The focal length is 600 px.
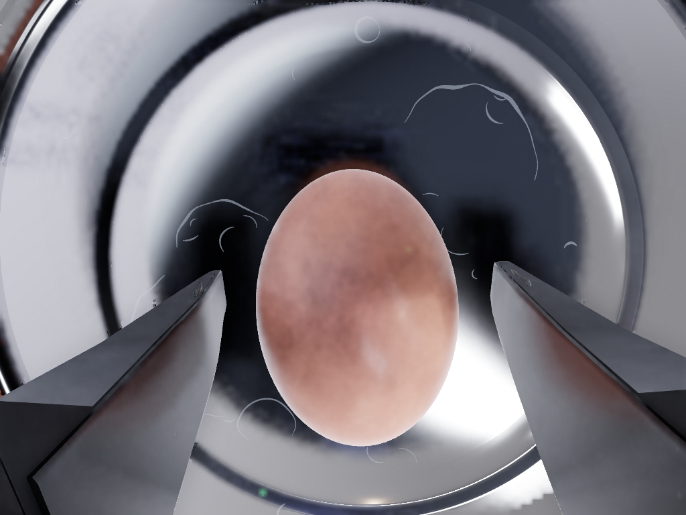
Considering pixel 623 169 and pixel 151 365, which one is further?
pixel 623 169

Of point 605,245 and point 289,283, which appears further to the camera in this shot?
point 605,245

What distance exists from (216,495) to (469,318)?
8.2 cm

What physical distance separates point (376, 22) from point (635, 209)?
7.6cm

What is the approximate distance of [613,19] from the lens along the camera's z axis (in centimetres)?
13.5

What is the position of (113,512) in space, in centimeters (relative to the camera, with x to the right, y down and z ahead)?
(-3.3, 3.7, 8.6)

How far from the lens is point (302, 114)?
0.454 feet

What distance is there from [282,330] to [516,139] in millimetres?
72

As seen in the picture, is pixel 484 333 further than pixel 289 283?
Yes

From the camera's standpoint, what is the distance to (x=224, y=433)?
15.5 cm

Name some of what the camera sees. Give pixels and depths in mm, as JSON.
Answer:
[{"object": "brown egg", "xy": [341, 320], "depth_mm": 106}]

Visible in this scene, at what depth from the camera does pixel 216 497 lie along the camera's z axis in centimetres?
16.0

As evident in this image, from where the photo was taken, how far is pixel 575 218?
5.65 inches

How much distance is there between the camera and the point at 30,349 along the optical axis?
151mm

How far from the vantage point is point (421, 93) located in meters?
0.137

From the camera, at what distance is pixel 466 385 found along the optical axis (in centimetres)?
15.1

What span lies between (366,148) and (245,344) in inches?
2.22

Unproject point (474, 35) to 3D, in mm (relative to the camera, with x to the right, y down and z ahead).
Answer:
(30, -51, 136)
